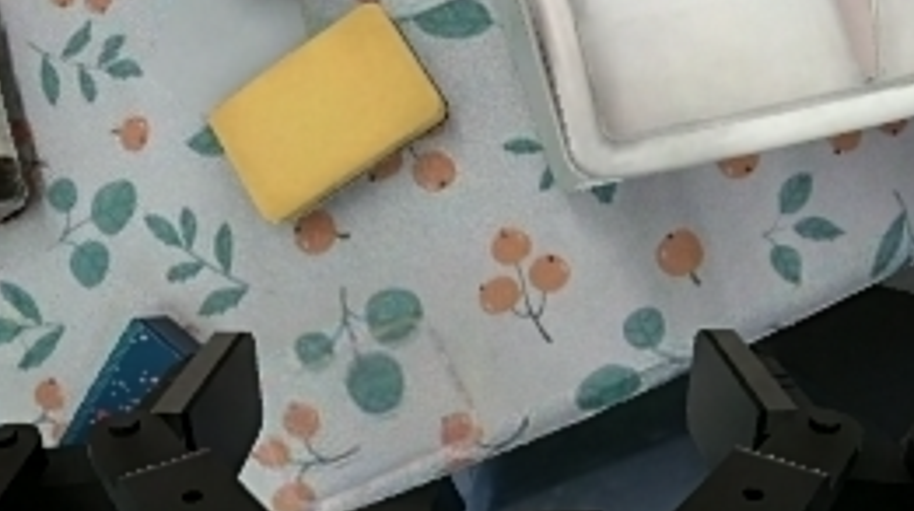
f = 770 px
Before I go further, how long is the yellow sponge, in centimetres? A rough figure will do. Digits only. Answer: 11
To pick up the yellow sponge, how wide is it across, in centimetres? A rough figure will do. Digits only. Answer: 8
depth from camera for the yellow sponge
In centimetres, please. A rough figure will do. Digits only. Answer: 38
